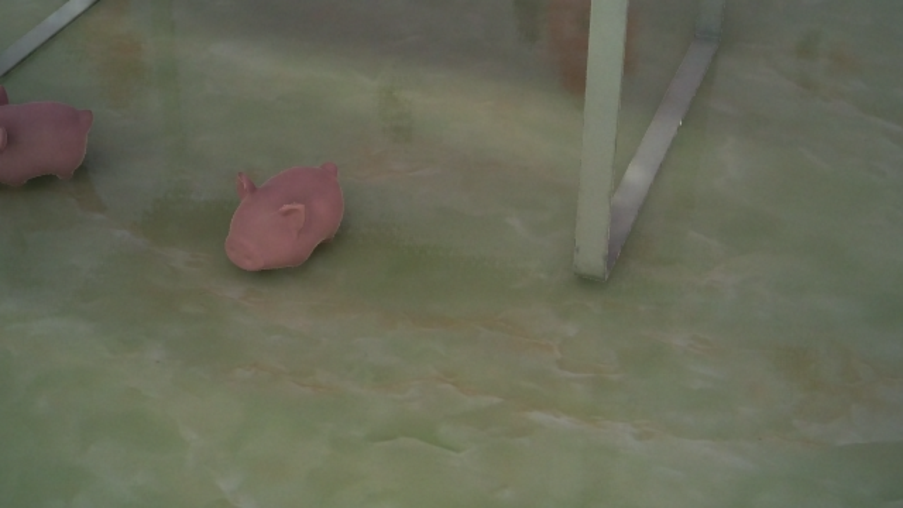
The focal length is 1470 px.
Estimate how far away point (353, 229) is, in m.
0.549
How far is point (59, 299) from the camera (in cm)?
50.9
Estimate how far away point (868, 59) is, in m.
0.668
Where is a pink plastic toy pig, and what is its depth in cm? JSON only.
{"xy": [291, 196], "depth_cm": 51.9}
